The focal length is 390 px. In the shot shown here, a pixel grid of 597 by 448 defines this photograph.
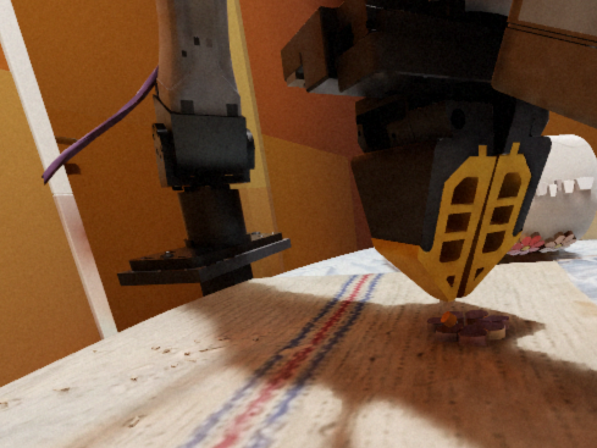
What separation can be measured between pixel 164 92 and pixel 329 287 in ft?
0.815

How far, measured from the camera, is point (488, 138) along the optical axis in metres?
0.125

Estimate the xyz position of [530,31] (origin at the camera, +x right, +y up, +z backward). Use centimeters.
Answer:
(5.0, 3.9, -8.1)

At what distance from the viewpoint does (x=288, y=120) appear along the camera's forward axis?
1964mm

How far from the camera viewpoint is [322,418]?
11.2 cm

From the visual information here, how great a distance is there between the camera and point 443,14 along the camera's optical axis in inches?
4.59

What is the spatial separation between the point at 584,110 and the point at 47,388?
208mm

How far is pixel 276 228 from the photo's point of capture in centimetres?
165.6

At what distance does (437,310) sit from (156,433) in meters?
0.140

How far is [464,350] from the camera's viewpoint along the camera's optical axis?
0.140 metres

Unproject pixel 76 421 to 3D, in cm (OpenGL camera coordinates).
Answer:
(-6.9, -6.8, -14.2)

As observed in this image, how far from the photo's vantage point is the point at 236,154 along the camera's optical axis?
1.494ft

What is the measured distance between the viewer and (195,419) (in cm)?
12.7

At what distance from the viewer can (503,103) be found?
0.425 ft

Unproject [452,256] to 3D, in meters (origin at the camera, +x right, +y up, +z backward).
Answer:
(0.063, -0.013, -0.145)

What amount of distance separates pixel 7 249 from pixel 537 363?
88.2cm
